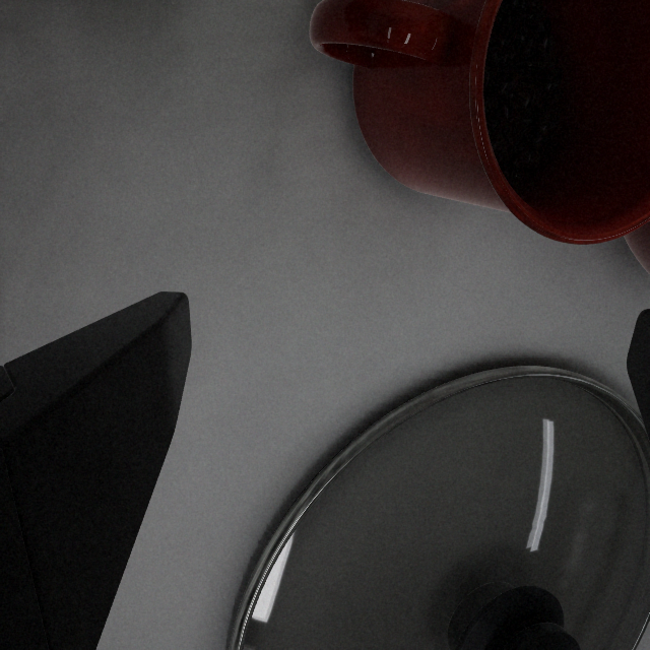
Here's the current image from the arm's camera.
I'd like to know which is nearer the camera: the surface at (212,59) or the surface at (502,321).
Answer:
surface at (212,59)
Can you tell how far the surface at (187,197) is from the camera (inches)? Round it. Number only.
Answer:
9
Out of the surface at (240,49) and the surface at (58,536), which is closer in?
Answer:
surface at (58,536)
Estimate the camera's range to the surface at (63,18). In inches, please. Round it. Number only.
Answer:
8
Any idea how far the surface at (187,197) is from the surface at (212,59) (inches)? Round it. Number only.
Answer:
2
